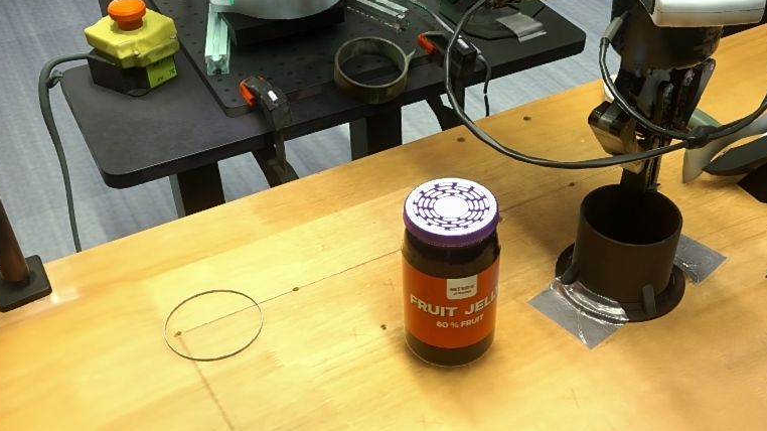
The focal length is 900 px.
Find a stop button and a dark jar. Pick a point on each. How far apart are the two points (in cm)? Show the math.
Stop button: at (144, 42), depth ≈ 100.5 cm
Dark jar: at (454, 276), depth ≈ 61.8 cm
Gap across the image ≈ 40.6 cm
Depth gap = 100.5 - 61.8 = 38.7 cm
Distance = √(gap across the image² + depth gap²) = √(40.6² + 38.7²) = 56.1 cm
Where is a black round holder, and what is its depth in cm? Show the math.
Pixel: (609, 262)
Edge pixels: (556, 323), (677, 207)
Span in pixels = √((677 - 556)² + (323 - 207)²) = 168 px
Actual span ≈ 13.4 cm
Depth = focal length · actual span / span in pixels = 900 · 13.4 / 168 = 71.8 cm
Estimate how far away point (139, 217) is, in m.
2.23
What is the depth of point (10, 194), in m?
2.32
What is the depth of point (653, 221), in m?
0.75
